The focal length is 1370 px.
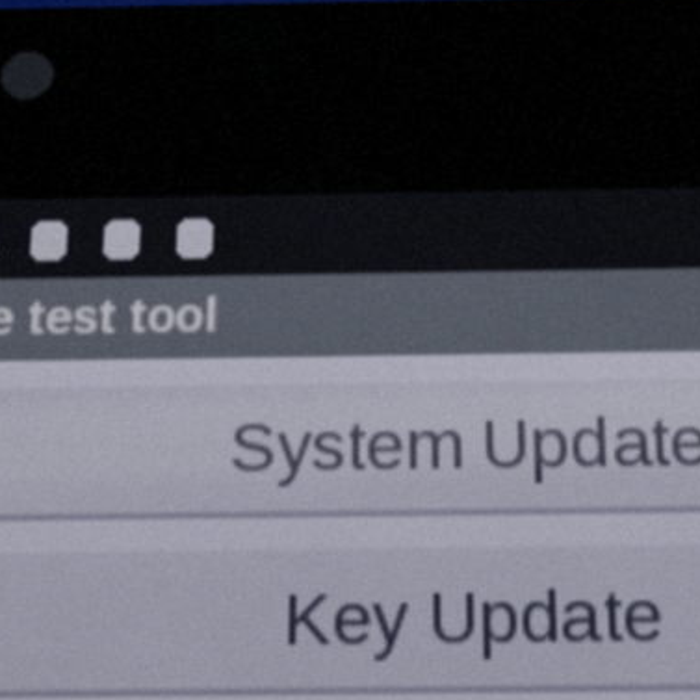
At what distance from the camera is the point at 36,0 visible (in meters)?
0.081

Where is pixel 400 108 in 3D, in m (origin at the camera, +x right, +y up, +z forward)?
(0.003, 0.013, 0.077)

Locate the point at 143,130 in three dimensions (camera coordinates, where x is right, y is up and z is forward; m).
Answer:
(-0.011, 0.012, 0.078)

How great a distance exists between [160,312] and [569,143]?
2.4cm

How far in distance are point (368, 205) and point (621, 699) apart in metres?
0.029

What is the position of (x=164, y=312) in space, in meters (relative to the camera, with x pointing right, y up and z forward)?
(-0.010, 0.002, 0.075)

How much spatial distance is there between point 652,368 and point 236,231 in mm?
24

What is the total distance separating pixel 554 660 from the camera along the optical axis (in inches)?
2.66

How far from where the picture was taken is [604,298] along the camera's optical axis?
0.073 meters

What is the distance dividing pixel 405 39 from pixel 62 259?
23 millimetres

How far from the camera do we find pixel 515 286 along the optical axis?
7.4cm

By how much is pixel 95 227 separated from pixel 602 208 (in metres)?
0.028

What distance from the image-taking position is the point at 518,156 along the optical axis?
76 mm

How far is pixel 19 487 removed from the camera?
7.2 cm

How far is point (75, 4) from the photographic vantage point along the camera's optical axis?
3.19 inches

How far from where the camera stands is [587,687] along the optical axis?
6.7 cm

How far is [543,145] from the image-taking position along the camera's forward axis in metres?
0.076
